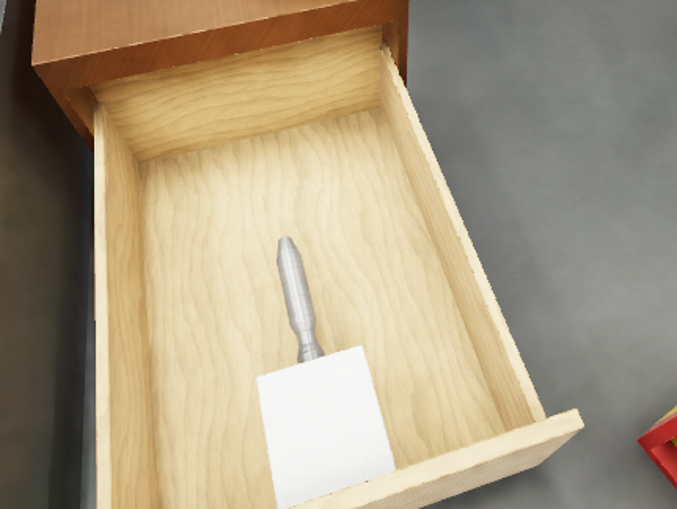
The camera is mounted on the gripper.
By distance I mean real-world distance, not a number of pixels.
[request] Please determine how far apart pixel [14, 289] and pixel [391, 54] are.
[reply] 0.135 m
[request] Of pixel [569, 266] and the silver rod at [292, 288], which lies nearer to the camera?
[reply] the silver rod at [292, 288]
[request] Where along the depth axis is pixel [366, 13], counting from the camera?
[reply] 0.174 m
